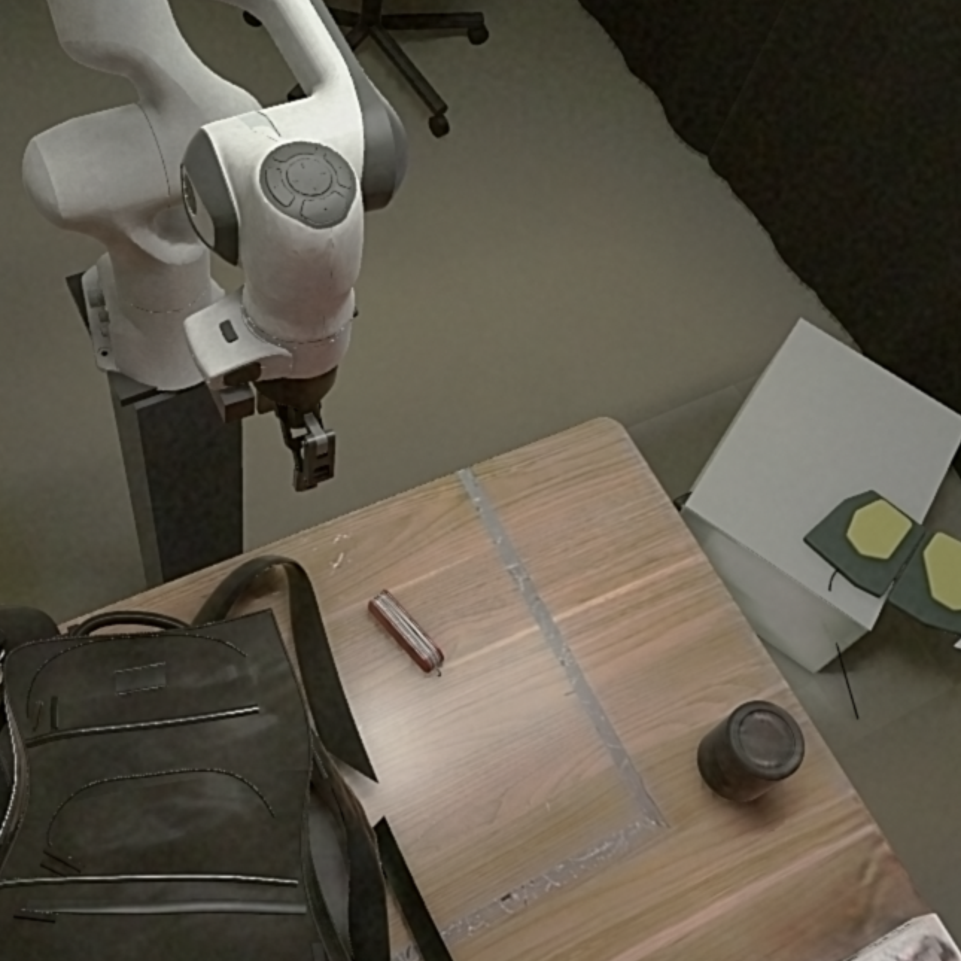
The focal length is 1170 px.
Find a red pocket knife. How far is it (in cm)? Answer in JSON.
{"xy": [397, 629], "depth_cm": 129.8}
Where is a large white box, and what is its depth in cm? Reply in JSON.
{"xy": [854, 465], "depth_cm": 226.4}
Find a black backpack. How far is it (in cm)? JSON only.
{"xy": [173, 847], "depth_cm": 105.6}
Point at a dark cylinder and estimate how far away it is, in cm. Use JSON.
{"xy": [745, 736], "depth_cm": 120.1}
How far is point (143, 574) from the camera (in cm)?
224.9
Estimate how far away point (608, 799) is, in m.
1.253
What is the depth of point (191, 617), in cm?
130.7
